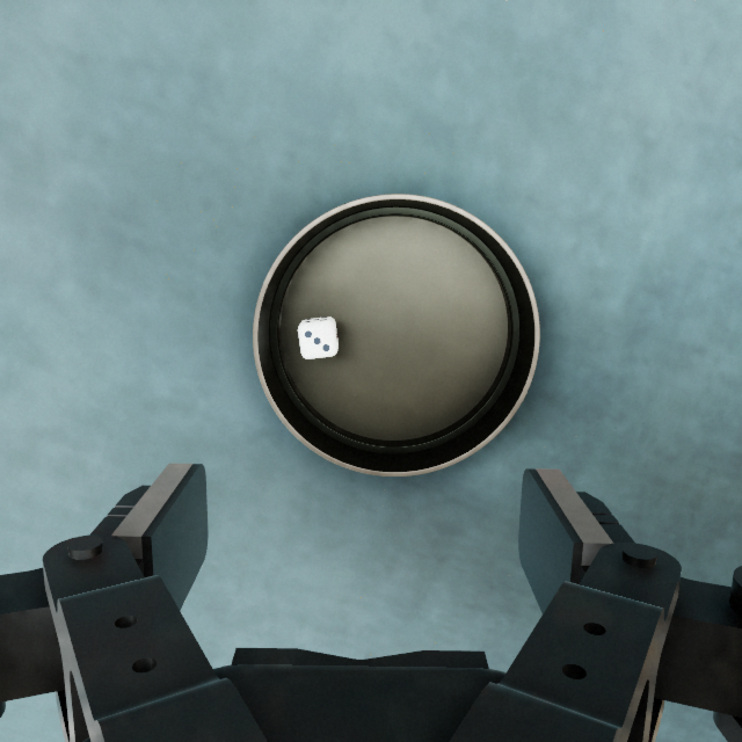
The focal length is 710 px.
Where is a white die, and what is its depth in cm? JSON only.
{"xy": [320, 336], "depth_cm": 20.7}
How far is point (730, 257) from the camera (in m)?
0.218
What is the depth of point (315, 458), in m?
0.231
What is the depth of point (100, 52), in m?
0.203
